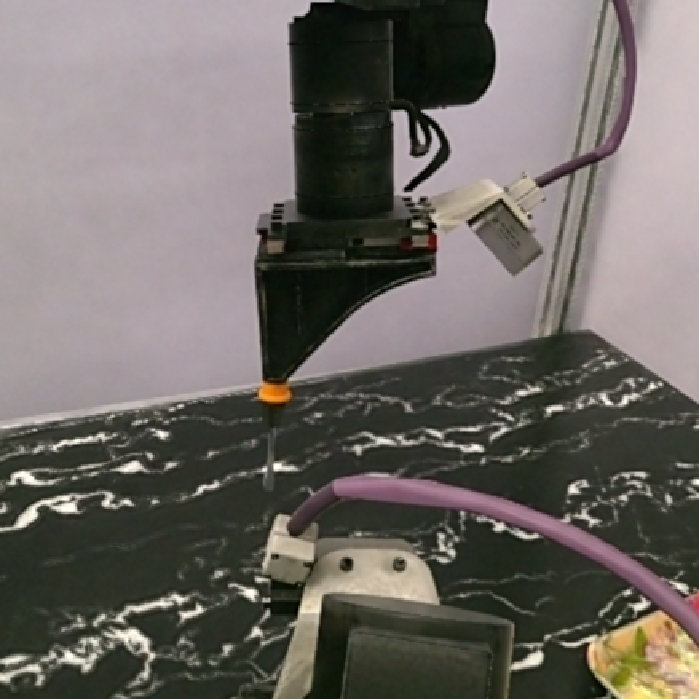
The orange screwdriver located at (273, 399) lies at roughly 0.579 m from the camera.
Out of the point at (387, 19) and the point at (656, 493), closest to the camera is the point at (387, 19).
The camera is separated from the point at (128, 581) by 0.631 m.
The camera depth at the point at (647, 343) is 0.960 m.
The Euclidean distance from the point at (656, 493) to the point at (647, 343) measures 0.232 m.
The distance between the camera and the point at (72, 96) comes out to 0.717 m.
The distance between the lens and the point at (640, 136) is 0.919 m.
